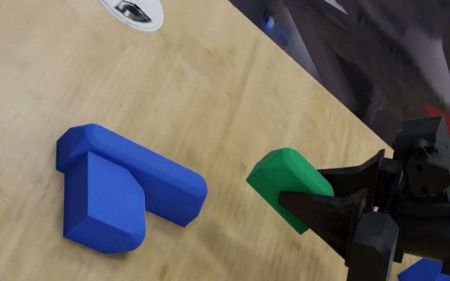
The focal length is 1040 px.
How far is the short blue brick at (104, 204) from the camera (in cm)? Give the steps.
Real size ≈ 7.4 cm
Edge pixels: (104, 158), (104, 253)
Size in pixels = 253 - 158 = 95 px
Distance from the camera = focal length · real size / size in pixels = 1040 · 7.4 / 95 = 81.0 cm
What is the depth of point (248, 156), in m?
1.01
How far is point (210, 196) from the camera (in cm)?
92.9
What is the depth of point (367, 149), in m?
1.19
